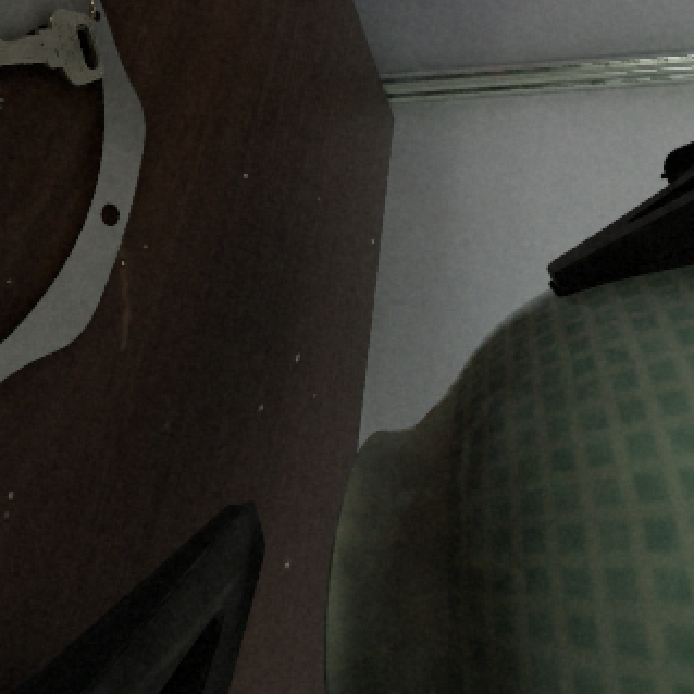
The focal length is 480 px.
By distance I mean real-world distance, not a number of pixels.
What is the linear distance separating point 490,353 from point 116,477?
196 mm

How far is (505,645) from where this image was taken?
5.3 cm

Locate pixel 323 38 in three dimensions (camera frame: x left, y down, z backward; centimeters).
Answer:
(2.0, -26.7, -36.9)

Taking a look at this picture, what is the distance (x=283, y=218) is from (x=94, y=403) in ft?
0.566

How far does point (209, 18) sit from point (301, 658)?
43.5cm

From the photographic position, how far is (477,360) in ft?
0.251

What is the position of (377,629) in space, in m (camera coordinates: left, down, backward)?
(-0.006, 0.035, -0.076)

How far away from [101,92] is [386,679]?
0.209 meters

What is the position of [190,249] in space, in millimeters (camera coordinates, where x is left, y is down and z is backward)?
(73, -54, -251)

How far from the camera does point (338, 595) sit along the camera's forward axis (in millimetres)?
79

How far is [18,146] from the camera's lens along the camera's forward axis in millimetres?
166

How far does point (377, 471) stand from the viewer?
87 mm

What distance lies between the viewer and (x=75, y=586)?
221 millimetres

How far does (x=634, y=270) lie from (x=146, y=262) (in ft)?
0.684

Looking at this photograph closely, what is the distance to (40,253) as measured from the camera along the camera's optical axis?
181 mm

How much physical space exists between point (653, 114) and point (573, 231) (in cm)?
20.3

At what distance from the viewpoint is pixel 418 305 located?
0.555 metres

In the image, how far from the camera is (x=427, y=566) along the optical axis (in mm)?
67
